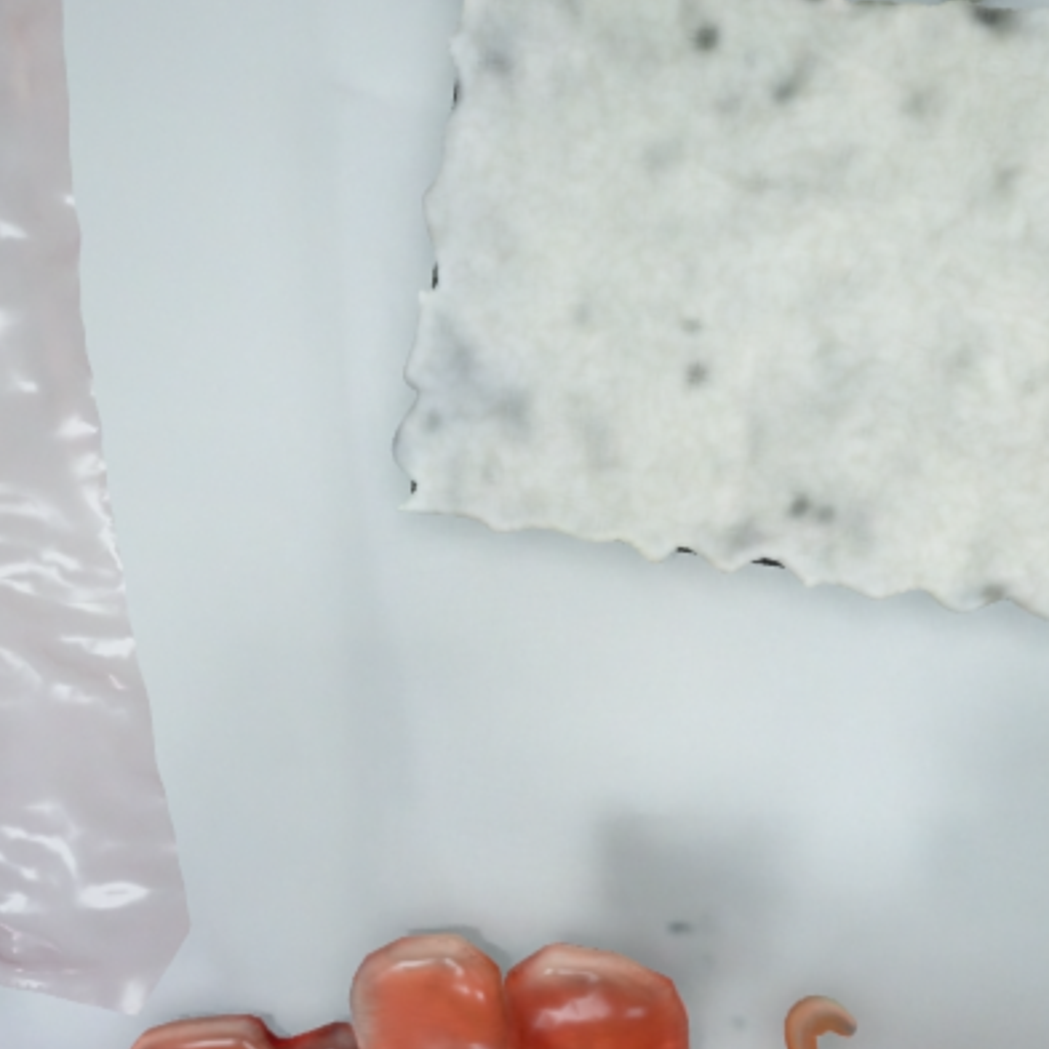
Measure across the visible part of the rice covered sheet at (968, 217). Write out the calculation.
Actual size ≈ 10.4 cm
Edge pixels: (913, 589), (1000, 8)
Size in pixels = sqrt((1000 - 913)^2 + (589 - 8)^2) = 587 px
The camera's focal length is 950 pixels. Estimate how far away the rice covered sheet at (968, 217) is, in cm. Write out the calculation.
Depth = focal length * actual size / size in pixels = 950 * 10.4 / 587 = 16.8 cm
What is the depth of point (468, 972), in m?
0.193
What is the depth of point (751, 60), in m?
0.171
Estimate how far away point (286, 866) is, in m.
0.202
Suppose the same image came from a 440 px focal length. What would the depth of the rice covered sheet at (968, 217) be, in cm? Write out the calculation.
Depth = focal length * actual size / size in pixels = 440 * 10.4 / 587 = 7.8 cm
